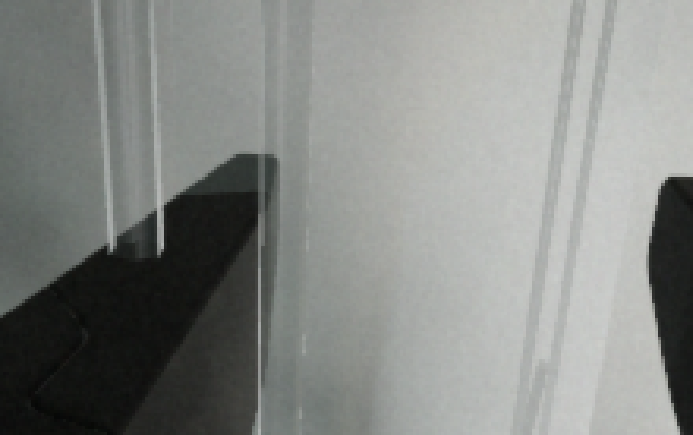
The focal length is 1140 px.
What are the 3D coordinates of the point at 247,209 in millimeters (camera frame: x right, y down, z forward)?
(-8, -1, 91)

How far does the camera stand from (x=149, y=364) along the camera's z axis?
0.217 ft

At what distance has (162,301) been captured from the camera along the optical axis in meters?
0.074

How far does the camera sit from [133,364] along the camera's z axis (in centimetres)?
6.6

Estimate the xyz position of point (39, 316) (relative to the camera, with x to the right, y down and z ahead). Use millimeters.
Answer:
(-19, 6, 71)

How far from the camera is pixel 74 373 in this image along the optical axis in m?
0.065

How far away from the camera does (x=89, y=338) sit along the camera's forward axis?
0.226 ft

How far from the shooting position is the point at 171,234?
8.5 cm

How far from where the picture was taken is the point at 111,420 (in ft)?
0.198

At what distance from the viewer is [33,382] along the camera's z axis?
2.51 inches

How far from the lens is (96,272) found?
7.8cm
